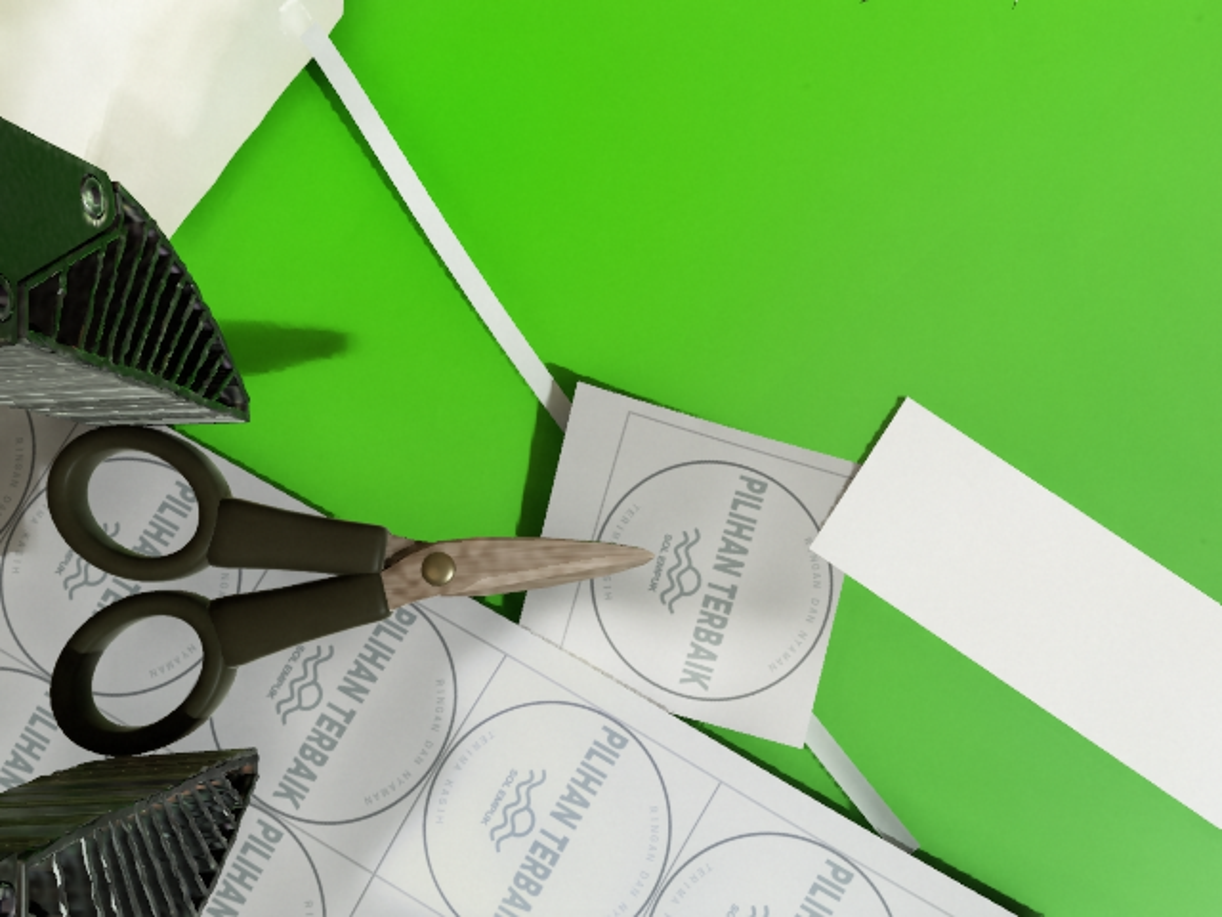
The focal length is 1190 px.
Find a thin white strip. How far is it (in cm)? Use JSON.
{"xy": [340, 77], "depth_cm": 23.9}
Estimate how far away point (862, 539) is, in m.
0.233
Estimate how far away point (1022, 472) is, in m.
0.235
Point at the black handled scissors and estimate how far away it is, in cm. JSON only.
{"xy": [319, 610], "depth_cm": 18.4}
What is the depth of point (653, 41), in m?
0.245
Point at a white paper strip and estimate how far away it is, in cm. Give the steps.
Position in the image: (915, 509)
Edges: (1013, 687), (1116, 535)
Size in pixels = √((1116 - 1013)² + (687 - 535)²) = 184 px
Physical size ≈ 3.6 cm
Distance from the camera = focal length · physical size / size in pixels = 1190 · 3.6 / 184 = 23.3 cm
